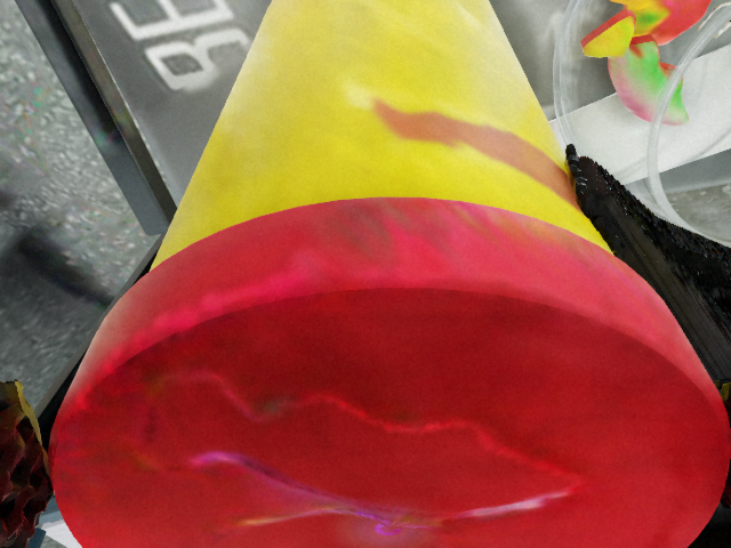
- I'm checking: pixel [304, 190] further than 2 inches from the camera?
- yep
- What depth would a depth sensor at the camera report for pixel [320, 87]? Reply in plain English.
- Looking through the camera, pixel [320, 87] is about 3.8 inches away.
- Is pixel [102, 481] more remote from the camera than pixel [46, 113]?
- nope
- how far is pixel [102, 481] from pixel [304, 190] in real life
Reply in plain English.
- A straight line from pixel [304, 190] to pixel [102, 481] would be 1.7 inches long.
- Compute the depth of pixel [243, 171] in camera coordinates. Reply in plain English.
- From the lens, pixel [243, 171] is about 3.2 inches away.
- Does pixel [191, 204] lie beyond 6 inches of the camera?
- nope
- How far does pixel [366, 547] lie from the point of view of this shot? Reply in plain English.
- Pixel [366, 547] is at a depth of 3.3 inches.
